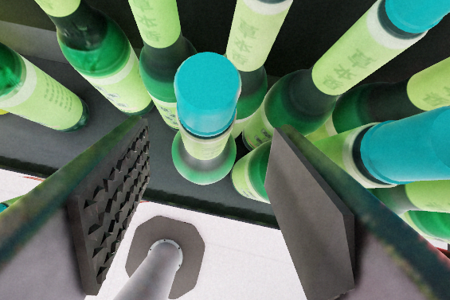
### Sideways distance, fingertips to the green glass bottle near [115, 72]? Answer in cm. Leave out the unit. Use signs: + is right.
-7.6

### Quick one: lateral offset from the jaws to the spot at pixel [283, 51]? Answer in cm. Leave out the unit. Count right as positive.
6.1

### Quick check: fingertips to the green glass bottle near [115, 72], along the approach axis, how far? Answer in cm. Leave out the unit.
11.9

